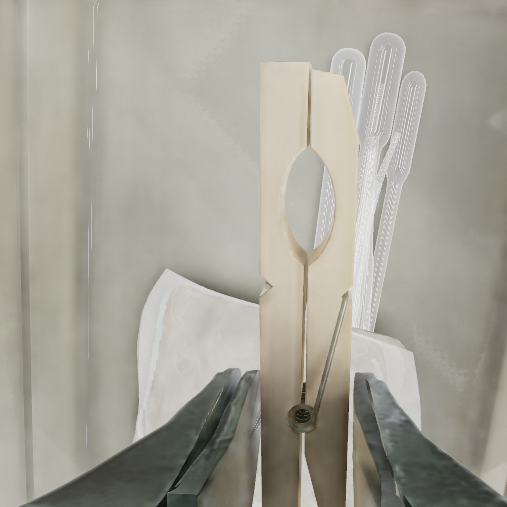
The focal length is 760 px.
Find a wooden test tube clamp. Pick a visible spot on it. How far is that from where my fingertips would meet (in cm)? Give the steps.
Where the fingertips would meet: at (306, 346), depth ~ 13.9 cm
Wooden test tube clamp: at (328, 101), depth ~ 12.3 cm
Ahead = object depth - fingertip depth = 12.3 - 13.9 = -1.6 cm
Right of the fingertips ~ 0.3 cm
Down from the fingertips ~ -4.0 cm
Total distance = sqrt(ahead**2 + right**2 + down**2) = sqrt((-1.6)**2 + 0.3**2 + (-4.0)**2) = 4.3 cm
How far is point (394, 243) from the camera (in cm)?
28.9
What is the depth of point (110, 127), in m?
0.290
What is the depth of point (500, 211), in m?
0.281
